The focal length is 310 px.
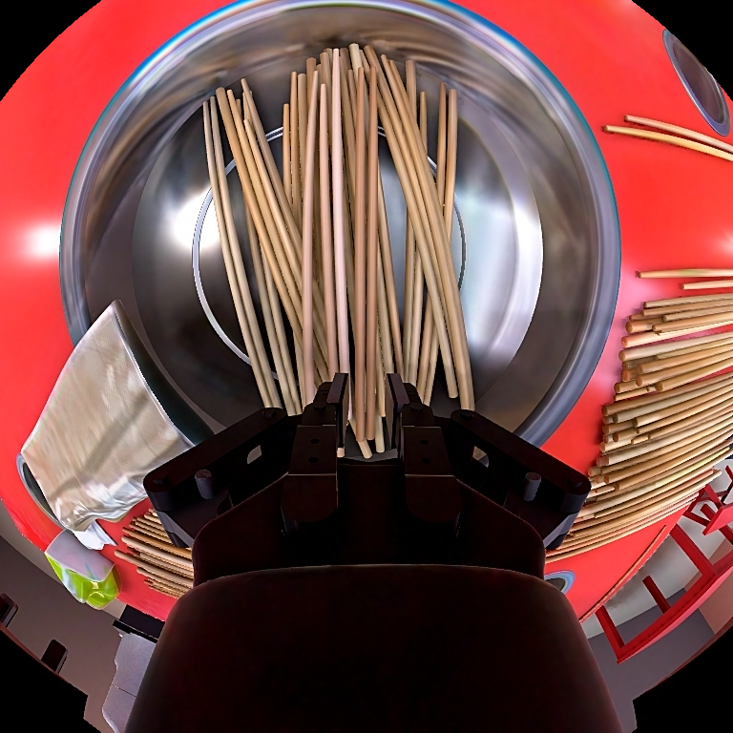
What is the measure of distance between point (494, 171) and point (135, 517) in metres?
0.410

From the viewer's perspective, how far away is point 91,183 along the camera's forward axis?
0.122 m

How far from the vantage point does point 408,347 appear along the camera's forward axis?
0.701 feet

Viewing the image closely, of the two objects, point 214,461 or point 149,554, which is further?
point 149,554

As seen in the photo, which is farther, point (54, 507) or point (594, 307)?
point (54, 507)

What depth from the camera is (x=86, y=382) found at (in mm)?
146

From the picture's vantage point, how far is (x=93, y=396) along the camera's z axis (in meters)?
0.148

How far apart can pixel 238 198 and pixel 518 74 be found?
201 mm

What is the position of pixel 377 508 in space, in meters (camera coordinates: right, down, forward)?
(0.003, 0.034, 0.070)

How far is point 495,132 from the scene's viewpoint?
0.547 feet

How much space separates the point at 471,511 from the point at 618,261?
0.590ft

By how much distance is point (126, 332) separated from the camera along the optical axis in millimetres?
137

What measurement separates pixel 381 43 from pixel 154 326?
10.77 inches

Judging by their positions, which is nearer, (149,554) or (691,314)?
(691,314)

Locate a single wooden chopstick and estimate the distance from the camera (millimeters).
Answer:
(372,313), 193 millimeters

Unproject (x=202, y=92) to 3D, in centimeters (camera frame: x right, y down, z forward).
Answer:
(-11.9, -19.9, 14.1)

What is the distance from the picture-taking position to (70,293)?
14.1 cm

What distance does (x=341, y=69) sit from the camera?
14.1 cm
